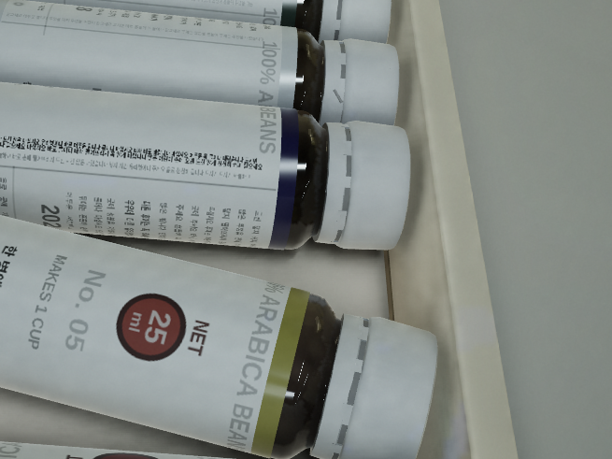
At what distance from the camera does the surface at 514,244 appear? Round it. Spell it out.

nineteen centimetres

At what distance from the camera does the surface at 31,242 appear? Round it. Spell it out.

thirteen centimetres

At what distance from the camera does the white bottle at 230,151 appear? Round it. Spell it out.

fifteen centimetres

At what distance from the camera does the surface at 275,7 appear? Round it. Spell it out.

nineteen centimetres

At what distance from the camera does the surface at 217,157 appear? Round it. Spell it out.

fifteen centimetres

